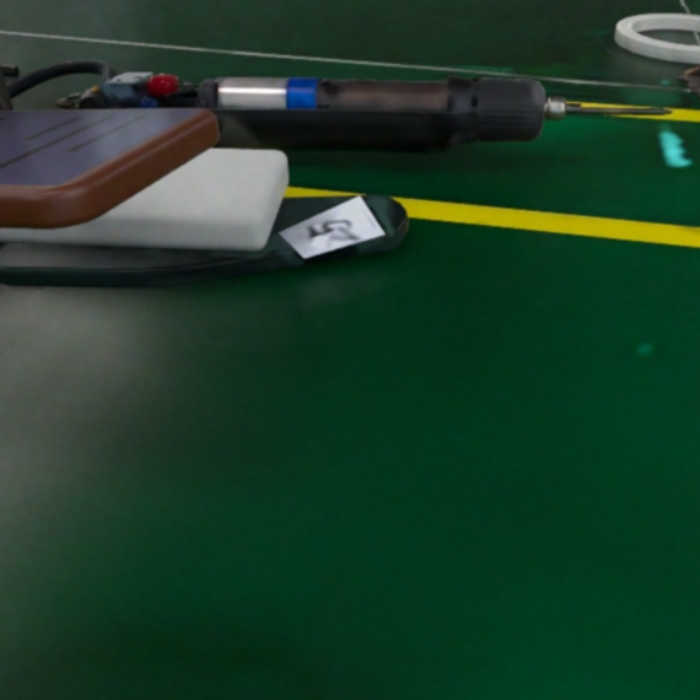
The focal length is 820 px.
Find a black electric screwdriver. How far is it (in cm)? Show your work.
Pixel: (369, 127)
Edges: (363, 152), (364, 80)
Size in the image = sqrt((364 - 363)^2 + (152 - 80)^2) = 72 px
True size ≈ 3.5 cm
Depth = focal length * true size / size in the image = 820 * 3.5 / 72 = 39.9 cm
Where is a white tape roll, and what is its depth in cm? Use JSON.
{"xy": [636, 43], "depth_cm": 60.3}
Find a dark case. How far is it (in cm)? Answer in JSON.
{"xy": [370, 232], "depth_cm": 35.6}
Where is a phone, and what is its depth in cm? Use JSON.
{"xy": [91, 163], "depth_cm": 18.4}
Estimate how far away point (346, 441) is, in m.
0.264
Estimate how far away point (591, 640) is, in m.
0.206
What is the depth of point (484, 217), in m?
0.391
